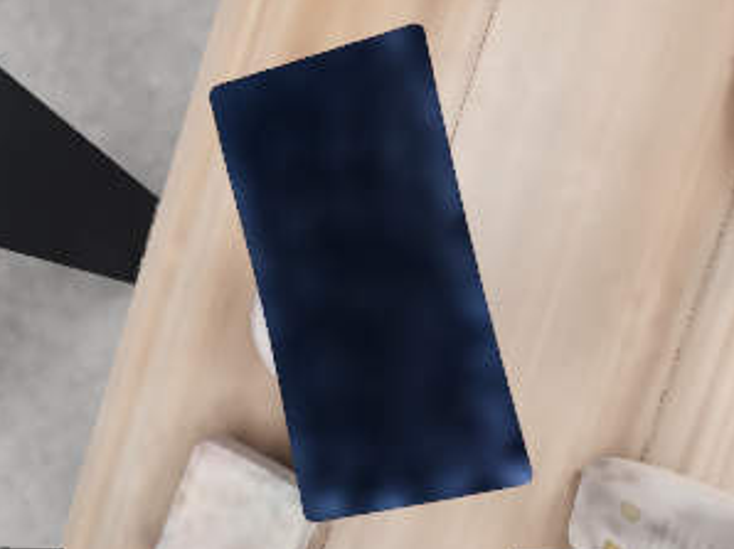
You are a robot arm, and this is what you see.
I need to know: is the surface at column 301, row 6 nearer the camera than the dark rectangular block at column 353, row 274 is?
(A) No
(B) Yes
A

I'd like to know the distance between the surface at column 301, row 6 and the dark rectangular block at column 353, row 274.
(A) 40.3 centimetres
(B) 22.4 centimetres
B

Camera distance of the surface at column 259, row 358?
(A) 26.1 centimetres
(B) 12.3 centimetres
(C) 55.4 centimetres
A

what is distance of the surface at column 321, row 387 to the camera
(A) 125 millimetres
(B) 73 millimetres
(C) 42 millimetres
A

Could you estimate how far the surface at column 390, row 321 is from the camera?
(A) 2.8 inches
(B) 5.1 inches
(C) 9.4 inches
B

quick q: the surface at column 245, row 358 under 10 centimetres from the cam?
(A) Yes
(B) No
B

